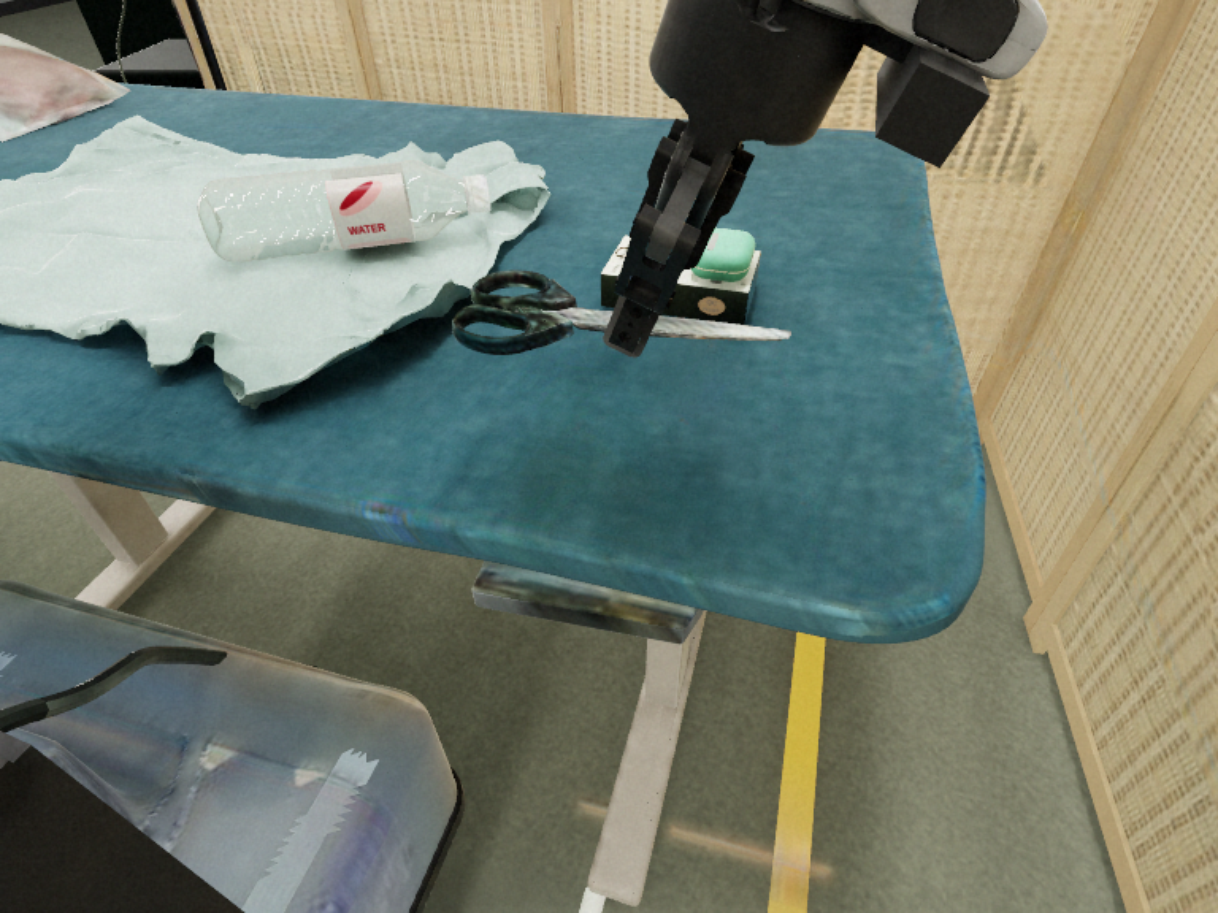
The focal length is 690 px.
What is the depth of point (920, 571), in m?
0.342
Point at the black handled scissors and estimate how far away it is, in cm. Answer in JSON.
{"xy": [533, 311], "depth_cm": 37.0}
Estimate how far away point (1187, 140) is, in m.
0.931
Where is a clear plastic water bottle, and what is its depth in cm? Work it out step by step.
Location: (243, 211)
Endpoints: (201, 223), (469, 197)
Apparent size = √((469 − 201)² + (223 − 197)²) = 269 px
Actual size ≈ 20.9 cm
Distance = focal length × actual size ÷ apparent size = 690 × 20.9 ÷ 269 = 53.6 cm
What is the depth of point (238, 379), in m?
0.437
